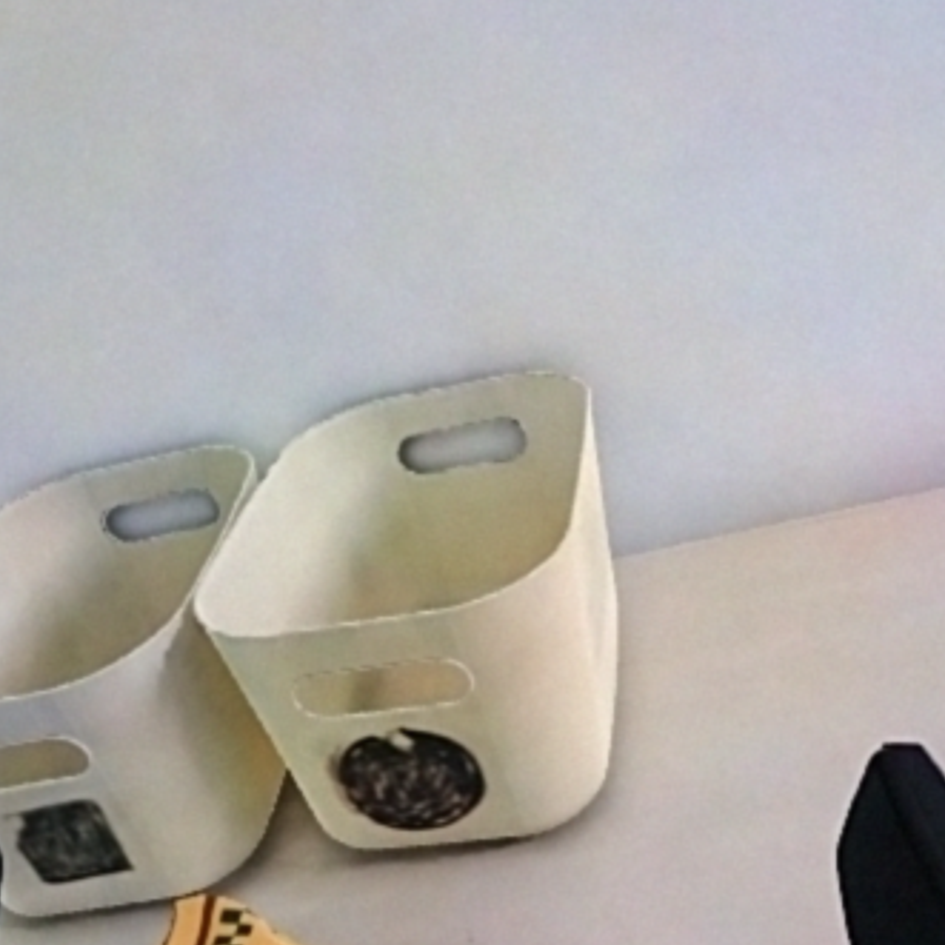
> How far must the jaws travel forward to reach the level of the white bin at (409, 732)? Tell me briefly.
Estimated 245 millimeters.
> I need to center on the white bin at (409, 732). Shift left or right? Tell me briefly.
left
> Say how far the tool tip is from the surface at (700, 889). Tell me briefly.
About 393 millimeters.
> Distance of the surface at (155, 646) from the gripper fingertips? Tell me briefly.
It's 400 millimeters.
